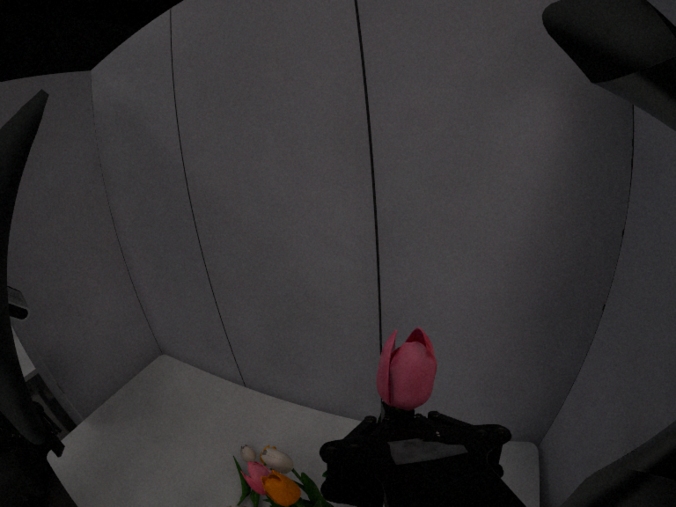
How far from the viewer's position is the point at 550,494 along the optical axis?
1.259ft

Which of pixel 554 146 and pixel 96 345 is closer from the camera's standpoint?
pixel 554 146

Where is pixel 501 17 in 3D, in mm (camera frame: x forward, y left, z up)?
(282, -224, 324)

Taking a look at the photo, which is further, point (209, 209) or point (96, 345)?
point (96, 345)

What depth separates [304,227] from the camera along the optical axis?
0.528m

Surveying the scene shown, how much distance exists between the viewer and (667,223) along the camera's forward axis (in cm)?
21.4

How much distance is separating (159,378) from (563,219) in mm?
1133

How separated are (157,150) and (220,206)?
0.752 feet

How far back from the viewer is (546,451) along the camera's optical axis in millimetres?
470

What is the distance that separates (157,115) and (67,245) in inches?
18.39

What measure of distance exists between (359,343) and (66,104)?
101.7 cm

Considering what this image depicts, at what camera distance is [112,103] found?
0.586 m

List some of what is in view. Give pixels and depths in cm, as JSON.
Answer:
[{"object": "orange-yellow tulip", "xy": [285, 495], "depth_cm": 24.9}]

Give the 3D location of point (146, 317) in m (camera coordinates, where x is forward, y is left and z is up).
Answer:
(0.890, 0.665, -0.222)

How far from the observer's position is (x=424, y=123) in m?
0.390

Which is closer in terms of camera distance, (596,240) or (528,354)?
(596,240)

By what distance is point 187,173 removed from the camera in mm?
575

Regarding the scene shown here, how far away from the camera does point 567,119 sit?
0.995 ft
